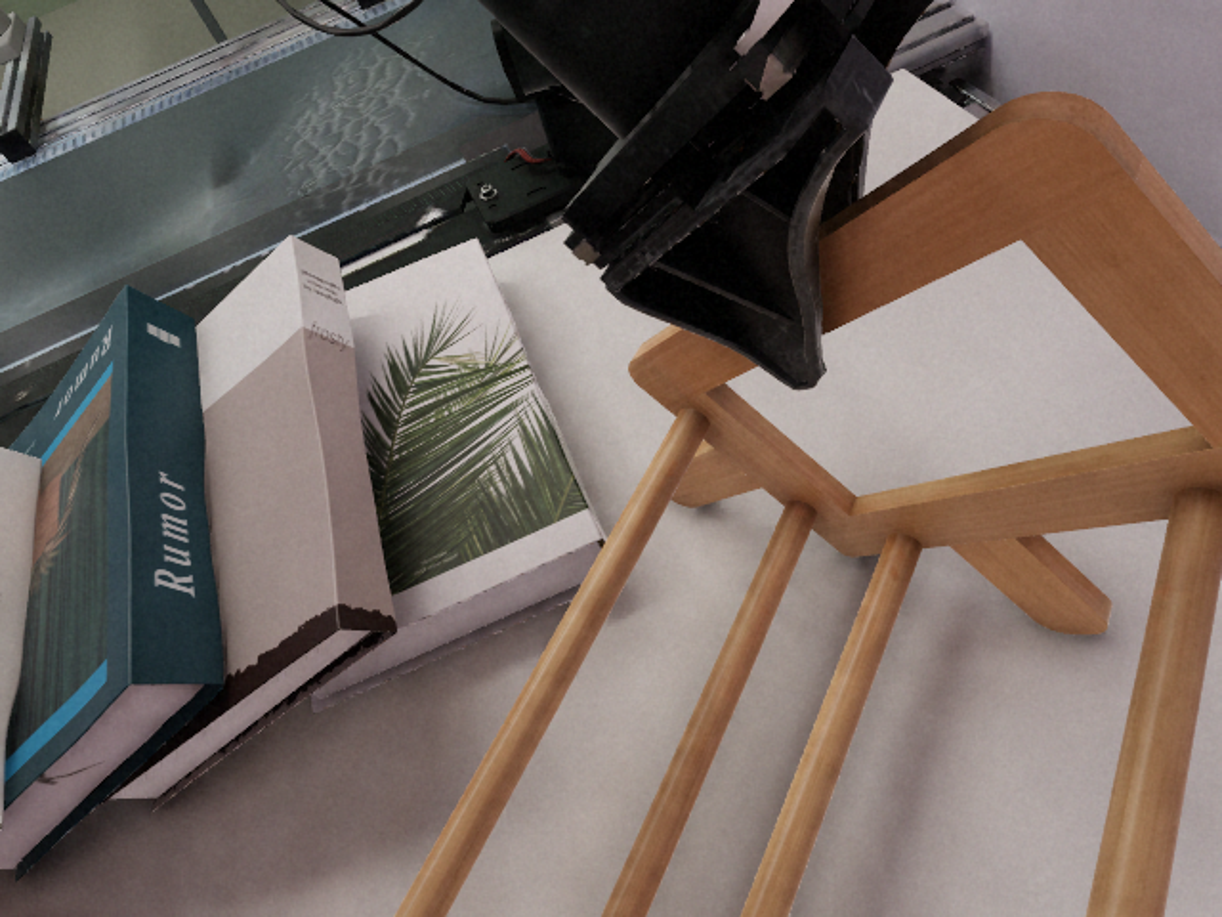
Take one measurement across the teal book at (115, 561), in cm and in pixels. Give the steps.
True size ≈ 28.0 cm
Opposite edges: (110, 792), (123, 288)
Size in the image = √((123 - 110)² + (792 - 288)²) = 504 px
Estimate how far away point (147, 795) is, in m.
0.383
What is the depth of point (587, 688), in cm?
37.7
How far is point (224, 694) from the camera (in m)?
0.337
